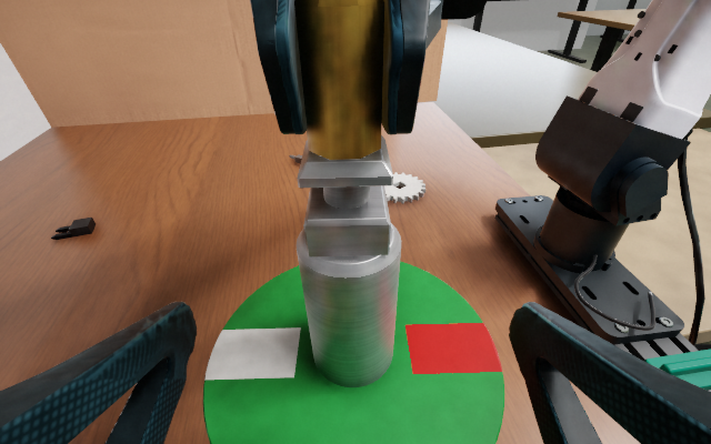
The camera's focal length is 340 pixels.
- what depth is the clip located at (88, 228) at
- 0.415 m
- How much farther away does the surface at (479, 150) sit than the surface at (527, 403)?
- 0.341 m
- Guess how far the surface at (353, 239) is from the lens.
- 0.057 m
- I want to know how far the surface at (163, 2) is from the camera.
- 0.607 m
